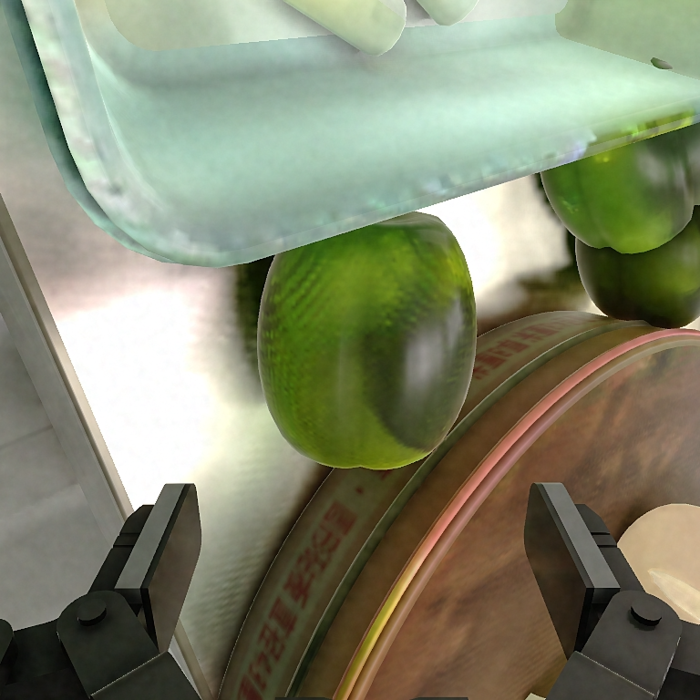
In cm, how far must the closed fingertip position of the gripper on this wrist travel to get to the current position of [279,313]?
7.4

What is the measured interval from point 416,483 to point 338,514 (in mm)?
43

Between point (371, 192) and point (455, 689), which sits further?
point (455, 689)

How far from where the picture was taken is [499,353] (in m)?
0.324

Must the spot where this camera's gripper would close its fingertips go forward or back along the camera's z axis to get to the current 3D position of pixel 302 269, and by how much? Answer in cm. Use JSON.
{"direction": "forward", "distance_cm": 3.9}

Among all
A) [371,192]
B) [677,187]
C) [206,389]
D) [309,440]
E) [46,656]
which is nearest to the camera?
[46,656]

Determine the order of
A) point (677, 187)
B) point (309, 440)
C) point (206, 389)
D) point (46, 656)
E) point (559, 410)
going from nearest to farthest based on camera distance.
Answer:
1. point (46, 656)
2. point (309, 440)
3. point (206, 389)
4. point (559, 410)
5. point (677, 187)

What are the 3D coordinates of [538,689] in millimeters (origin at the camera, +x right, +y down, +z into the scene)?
(105, 190, 329)

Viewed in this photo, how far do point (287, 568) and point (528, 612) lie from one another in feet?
0.411

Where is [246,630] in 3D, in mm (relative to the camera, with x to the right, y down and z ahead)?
(-51, 137, 288)

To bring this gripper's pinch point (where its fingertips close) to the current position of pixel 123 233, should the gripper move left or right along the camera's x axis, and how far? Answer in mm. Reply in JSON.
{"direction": "left", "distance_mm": 55}

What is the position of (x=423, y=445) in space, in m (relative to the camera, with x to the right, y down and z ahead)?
(0.027, 0.035, 0.219)

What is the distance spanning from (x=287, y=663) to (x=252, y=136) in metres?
0.221

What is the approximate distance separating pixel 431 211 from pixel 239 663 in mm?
243

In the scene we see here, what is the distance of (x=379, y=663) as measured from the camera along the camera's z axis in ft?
0.774

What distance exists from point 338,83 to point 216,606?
0.777ft

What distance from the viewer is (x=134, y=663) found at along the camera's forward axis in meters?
0.098

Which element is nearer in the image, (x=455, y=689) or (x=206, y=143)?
(x=206, y=143)

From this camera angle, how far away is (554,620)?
0.133 m

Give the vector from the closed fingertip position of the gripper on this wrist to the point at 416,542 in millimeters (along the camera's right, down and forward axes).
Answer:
(25, 42, 91)

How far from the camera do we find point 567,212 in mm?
330

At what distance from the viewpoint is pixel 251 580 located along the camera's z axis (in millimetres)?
289

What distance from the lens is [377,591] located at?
0.247m

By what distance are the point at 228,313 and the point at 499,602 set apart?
0.187 metres

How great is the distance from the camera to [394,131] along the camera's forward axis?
19.1cm

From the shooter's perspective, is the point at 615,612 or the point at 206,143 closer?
the point at 615,612

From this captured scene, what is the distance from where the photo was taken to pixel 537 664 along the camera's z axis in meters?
0.321
